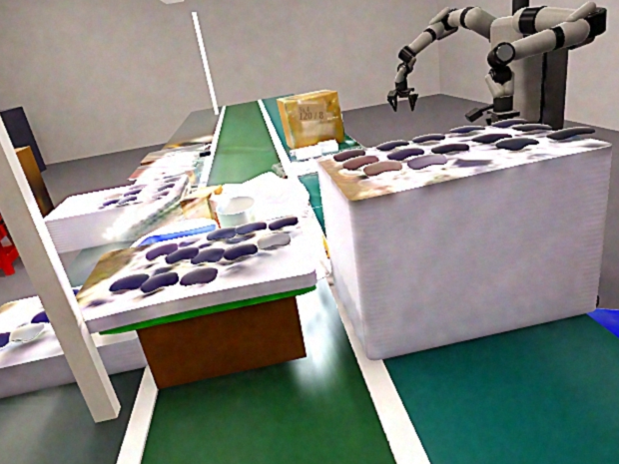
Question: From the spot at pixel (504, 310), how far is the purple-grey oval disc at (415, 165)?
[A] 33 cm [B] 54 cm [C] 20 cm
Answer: A

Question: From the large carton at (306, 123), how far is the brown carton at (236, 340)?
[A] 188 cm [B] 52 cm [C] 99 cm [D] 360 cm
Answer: A

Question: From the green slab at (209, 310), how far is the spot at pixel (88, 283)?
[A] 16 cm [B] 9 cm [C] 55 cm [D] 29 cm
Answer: D

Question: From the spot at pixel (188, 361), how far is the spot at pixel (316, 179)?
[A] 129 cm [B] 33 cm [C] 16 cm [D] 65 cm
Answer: A

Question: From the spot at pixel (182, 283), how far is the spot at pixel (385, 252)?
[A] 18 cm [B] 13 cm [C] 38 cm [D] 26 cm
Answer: C

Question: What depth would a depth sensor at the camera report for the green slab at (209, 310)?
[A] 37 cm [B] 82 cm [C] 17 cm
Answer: B

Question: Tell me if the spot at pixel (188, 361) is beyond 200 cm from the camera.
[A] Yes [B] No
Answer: B

